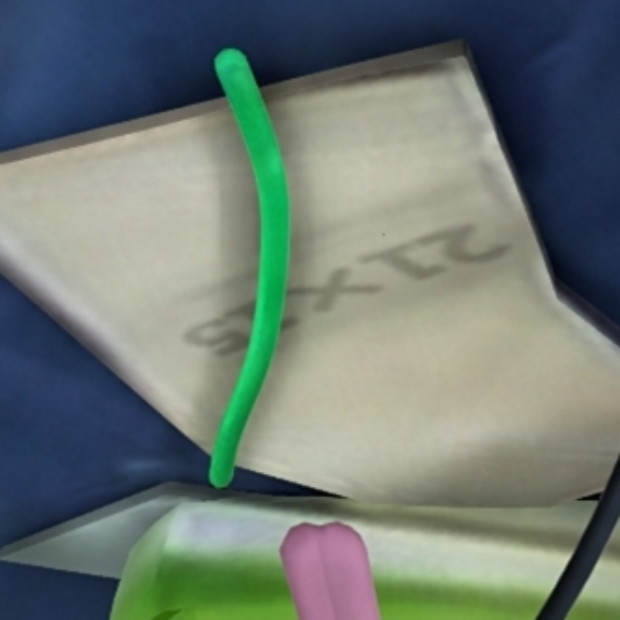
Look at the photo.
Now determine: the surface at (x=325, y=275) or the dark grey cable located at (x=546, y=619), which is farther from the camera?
surface at (x=325, y=275)
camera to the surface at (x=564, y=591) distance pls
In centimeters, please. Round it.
18
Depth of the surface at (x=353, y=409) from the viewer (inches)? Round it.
10
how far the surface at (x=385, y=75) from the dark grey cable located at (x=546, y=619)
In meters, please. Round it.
0.10
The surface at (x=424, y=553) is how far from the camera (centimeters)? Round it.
27
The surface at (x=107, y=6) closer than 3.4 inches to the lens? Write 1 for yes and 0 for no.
0
